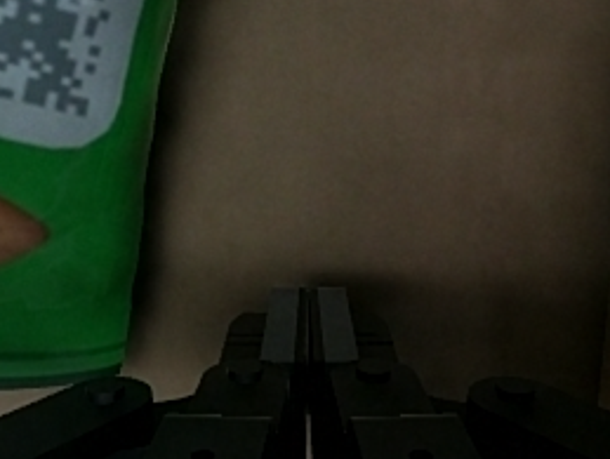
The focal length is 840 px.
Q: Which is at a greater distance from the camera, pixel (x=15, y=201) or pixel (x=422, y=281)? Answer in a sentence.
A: Measured from the camera, the farther of pixel (x=15, y=201) and pixel (x=422, y=281) is pixel (x=422, y=281).
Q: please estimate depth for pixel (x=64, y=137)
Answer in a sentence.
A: The range from the camera to pixel (x=64, y=137) is 13.4 centimeters.
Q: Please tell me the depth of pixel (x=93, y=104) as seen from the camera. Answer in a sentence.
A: The camera sees pixel (x=93, y=104) at a depth of 13.2 centimeters.
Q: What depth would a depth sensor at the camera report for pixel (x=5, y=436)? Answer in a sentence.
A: Measured from the camera, pixel (x=5, y=436) is 9.7 centimeters away.
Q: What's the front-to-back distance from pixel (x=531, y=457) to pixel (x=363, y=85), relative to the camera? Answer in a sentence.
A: In this image, pixel (x=363, y=85) is behind pixel (x=531, y=457) by roughly 6.1 centimeters.
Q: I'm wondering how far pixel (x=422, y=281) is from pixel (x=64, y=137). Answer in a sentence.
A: The Euclidean distance from pixel (x=64, y=137) to pixel (x=422, y=281) measures 7.5 centimeters.
